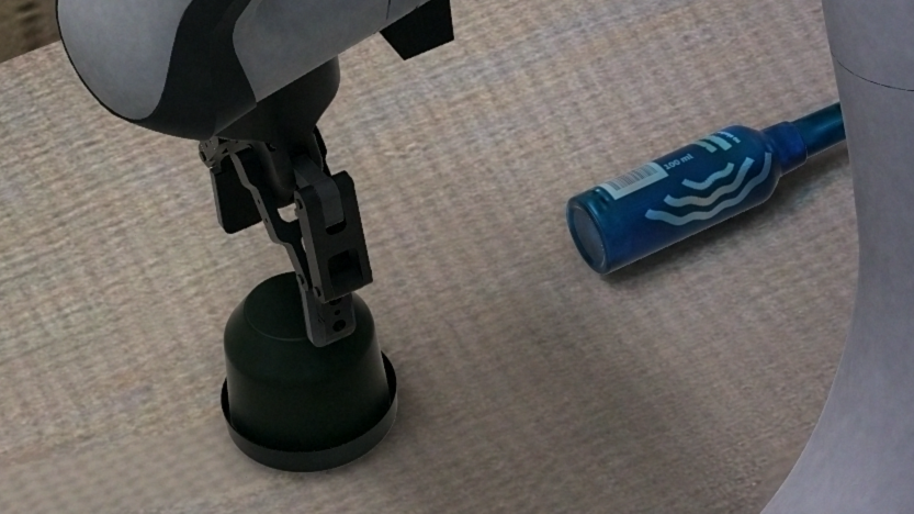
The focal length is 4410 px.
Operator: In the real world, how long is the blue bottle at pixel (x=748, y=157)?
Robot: 12 centimetres.
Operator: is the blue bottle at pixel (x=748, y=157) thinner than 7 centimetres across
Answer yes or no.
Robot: Yes.
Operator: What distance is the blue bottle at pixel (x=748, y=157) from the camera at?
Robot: 213 centimetres.
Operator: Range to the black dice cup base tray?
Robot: 205 centimetres.
